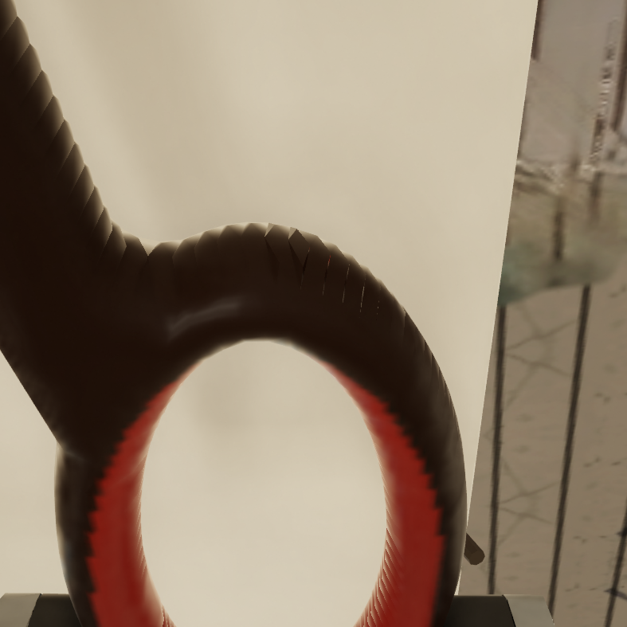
Q: Give the depth of pixel x=453, y=590 relative to the camera.
a) 134 millimeters b) 280 millimeters c) 92 millimeters d) 193 millimeters
A: c
Q: Does the scissors at x=4, y=202 lie beyond 40 millimeters of the camera?
a) No b) Yes
A: b
Q: camera to pixel x=161, y=605 distance pls
a) 99 millimeters b) 63 millimeters c) 155 millimeters d) 241 millimeters
A: a
Q: At what distance from the camera does pixel x=48, y=605 appear?
a) 104 millimeters b) 51 millimeters c) 73 millimeters d) 148 millimeters
A: a
Q: need distance pixel x=45, y=151 to the scissors at x=4, y=202
A: 4 millimeters
Q: distance from camera to pixel x=416, y=572?
a) 58 millimeters b) 88 millimeters
A: b
